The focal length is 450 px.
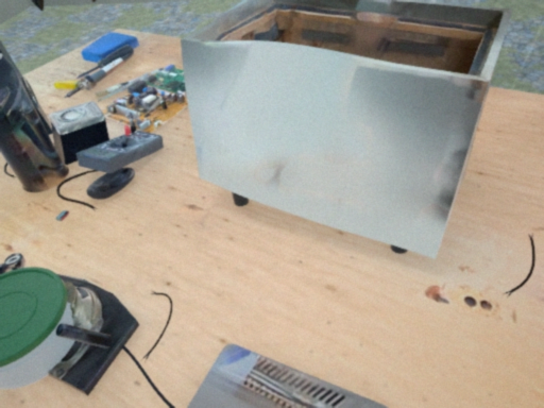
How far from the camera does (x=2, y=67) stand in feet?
1.921

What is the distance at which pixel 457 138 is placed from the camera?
39.2cm

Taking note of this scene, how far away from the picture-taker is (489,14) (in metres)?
0.491

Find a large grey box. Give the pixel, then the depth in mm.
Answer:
[262, 71], 452 mm

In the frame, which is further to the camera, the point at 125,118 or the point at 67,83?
the point at 67,83

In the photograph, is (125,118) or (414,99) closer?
(414,99)

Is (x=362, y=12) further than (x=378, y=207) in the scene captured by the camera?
Yes

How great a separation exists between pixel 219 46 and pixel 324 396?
0.347 meters

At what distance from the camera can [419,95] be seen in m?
0.388

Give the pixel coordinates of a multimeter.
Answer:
(121, 155)

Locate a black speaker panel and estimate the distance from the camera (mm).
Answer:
(86, 358), 455 mm

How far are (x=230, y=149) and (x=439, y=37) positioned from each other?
0.923 feet

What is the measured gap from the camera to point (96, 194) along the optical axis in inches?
25.40

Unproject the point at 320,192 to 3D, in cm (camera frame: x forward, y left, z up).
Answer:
(50.0, -5.4, 1.3)

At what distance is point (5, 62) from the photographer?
59.4 centimetres

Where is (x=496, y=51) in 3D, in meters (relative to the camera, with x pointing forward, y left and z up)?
(0.409, -0.207, 0.140)

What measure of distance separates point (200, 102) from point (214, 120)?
0.026m

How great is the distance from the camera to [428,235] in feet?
1.522

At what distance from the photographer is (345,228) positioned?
51.4 cm

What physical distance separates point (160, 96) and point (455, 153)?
0.638 metres
